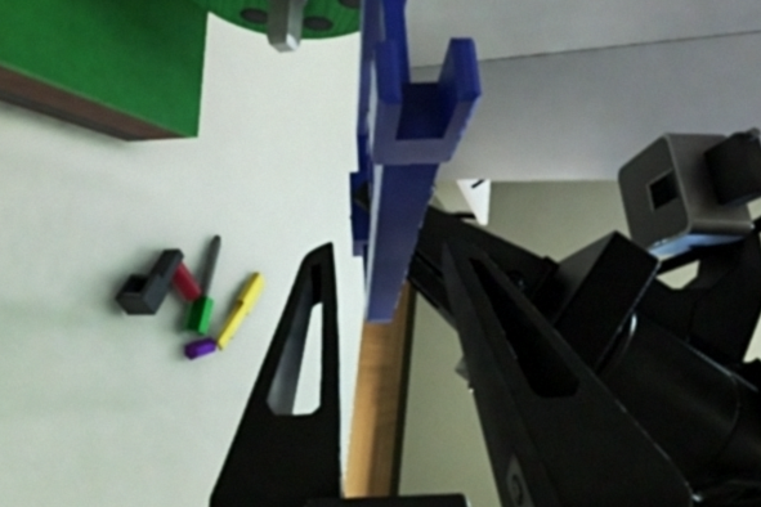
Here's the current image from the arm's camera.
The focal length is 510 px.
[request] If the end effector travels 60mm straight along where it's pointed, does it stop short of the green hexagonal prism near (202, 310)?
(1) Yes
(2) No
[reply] (1) Yes
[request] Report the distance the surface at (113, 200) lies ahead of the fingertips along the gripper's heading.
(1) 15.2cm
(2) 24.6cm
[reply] (1) 15.2cm
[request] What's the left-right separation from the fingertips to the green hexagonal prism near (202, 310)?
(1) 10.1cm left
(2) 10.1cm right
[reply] (1) 10.1cm left
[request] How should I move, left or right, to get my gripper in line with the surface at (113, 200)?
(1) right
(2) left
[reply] (2) left
